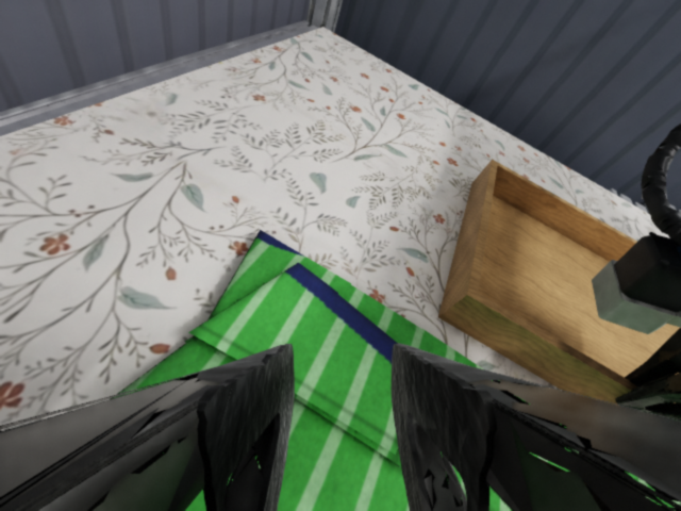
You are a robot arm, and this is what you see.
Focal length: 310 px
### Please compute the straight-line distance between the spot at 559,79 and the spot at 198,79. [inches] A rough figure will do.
23

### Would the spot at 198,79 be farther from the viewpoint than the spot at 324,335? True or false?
true

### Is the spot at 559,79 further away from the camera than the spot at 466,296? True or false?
true

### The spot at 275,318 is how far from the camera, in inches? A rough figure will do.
7

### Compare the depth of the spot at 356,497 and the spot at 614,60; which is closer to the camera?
spot at 356,497

